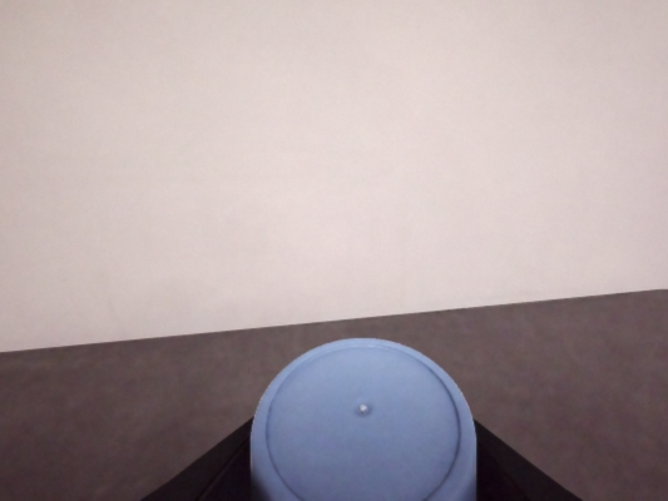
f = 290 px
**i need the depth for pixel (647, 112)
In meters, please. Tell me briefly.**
I'd say 0.382 m.

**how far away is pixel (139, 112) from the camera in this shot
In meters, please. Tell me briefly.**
The depth is 0.355 m.

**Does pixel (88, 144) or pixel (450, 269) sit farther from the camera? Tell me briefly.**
It's pixel (450, 269).

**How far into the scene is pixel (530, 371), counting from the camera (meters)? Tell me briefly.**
Its depth is about 0.344 m.

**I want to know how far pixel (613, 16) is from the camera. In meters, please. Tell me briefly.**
0.338 m from the camera.

